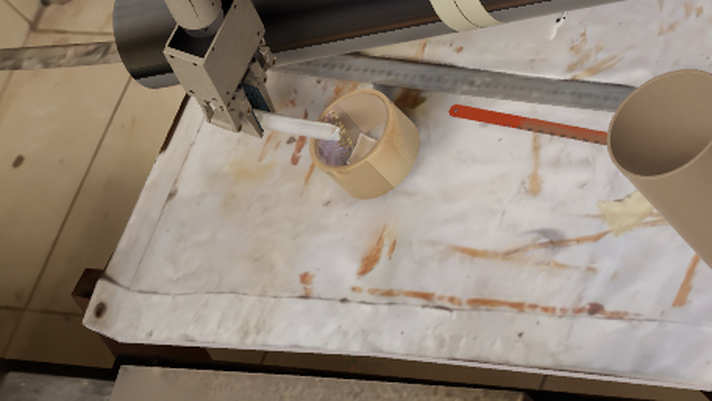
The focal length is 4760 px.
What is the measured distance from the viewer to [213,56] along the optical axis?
4085 millimetres

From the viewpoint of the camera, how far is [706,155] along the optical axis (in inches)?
142.13

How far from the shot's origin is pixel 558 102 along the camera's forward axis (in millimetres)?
4160

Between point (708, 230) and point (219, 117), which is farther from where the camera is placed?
point (219, 117)

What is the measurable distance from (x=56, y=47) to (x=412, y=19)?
551 mm

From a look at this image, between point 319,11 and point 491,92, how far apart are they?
17.6cm

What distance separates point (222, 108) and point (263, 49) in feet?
0.228

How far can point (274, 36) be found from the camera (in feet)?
14.091

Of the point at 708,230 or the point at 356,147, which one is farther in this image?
the point at 356,147

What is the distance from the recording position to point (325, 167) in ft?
13.806

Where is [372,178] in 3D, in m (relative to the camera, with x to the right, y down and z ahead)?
(0.014, -0.019, 4.202)

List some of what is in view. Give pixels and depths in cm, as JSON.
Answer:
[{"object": "orange hacksaw blade", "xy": [467, 114], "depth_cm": 421.4}, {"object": "beige masking tape roll", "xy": [359, 103], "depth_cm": 424.7}, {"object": "white marker", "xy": [277, 122], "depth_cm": 423.2}, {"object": "steel ruler", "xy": [442, 74], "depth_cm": 425.8}]

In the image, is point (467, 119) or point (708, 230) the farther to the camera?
point (467, 119)

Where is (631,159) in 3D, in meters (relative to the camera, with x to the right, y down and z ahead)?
(0.214, -0.031, 3.693)

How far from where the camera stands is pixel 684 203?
3644mm

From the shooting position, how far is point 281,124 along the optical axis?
4.228m

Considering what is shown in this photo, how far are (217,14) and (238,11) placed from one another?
42mm

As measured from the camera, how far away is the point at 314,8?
4.261 metres
